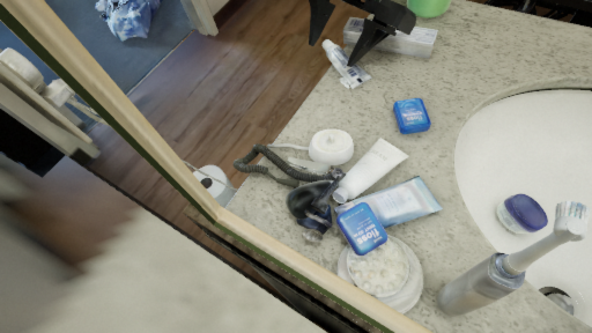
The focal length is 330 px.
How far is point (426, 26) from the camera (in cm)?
56.6
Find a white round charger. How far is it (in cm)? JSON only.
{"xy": [335, 141], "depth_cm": 44.8}
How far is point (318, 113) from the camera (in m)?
0.51
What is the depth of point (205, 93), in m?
1.76
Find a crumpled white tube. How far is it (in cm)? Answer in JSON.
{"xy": [339, 53], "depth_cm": 53.9}
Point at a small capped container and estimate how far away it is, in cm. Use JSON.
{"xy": [524, 212], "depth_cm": 46.2}
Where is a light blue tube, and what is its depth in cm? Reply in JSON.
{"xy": [399, 197], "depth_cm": 40.4}
